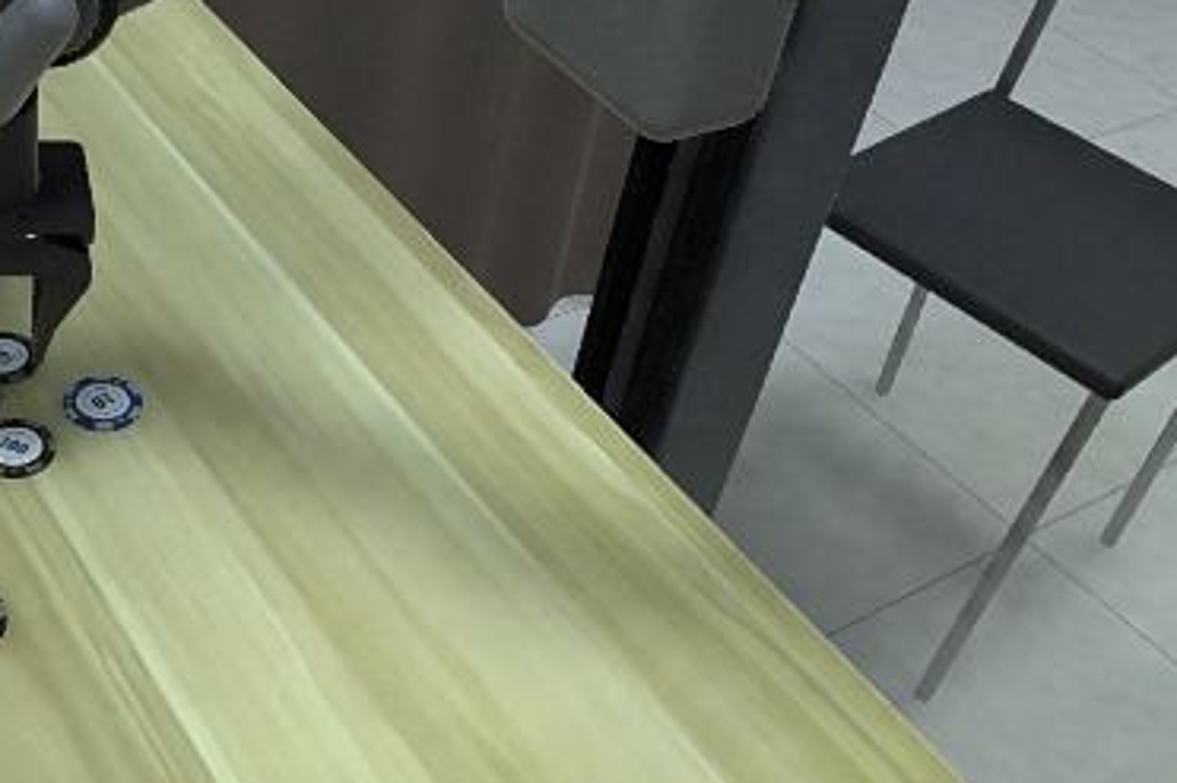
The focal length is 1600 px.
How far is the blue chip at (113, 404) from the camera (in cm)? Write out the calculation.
Real size ≈ 4.0 cm
Endpoints: (63, 404), (142, 404)
Size in the image = 142 - 63 = 79 px
Depth = focal length × real size / size in the image = 1600 × 4.0 / 79 = 81.0 cm
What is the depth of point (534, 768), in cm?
68.2
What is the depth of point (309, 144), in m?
1.021
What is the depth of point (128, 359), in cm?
84.5
